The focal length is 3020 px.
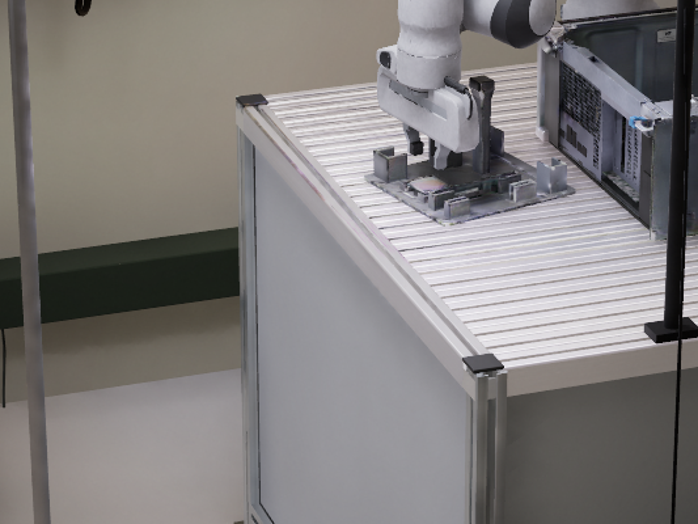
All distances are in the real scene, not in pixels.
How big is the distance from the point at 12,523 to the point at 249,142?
35.18 inches

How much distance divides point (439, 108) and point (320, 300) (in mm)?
386

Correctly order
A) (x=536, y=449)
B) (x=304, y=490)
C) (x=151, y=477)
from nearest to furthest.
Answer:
(x=536, y=449)
(x=304, y=490)
(x=151, y=477)

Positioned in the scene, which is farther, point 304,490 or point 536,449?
point 304,490

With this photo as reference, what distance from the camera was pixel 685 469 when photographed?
12.616 feet

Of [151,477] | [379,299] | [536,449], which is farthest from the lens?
[151,477]

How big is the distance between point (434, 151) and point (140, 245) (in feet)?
3.978

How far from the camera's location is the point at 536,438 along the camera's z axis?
12.311 ft

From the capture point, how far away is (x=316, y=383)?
439.6 centimetres

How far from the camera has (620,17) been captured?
4354mm

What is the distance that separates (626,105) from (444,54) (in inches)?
10.05

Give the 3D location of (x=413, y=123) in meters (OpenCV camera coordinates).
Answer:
(0.088, -0.190, 4.151)

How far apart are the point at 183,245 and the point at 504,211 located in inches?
53.22

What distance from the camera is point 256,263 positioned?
4630 millimetres

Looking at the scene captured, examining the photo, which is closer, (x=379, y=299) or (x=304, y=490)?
(x=379, y=299)

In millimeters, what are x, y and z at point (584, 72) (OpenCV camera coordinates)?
(328, -263, 4204)

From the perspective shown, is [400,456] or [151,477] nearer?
[400,456]

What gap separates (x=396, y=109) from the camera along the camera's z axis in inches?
164.61

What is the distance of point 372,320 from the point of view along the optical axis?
409.7cm

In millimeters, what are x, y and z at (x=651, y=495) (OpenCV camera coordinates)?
(385, 297, 3844)

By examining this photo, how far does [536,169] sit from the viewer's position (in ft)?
13.987

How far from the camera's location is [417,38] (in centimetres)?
406.5

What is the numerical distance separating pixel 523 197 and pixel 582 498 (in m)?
0.522
